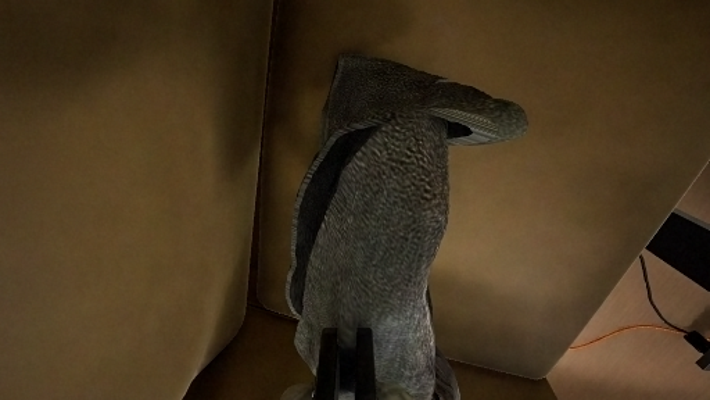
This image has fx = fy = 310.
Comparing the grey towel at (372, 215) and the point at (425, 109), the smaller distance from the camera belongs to the grey towel at (372, 215).
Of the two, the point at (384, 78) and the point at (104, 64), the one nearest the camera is the point at (104, 64).
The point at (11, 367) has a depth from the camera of 142mm.
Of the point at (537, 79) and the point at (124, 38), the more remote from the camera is the point at (537, 79).
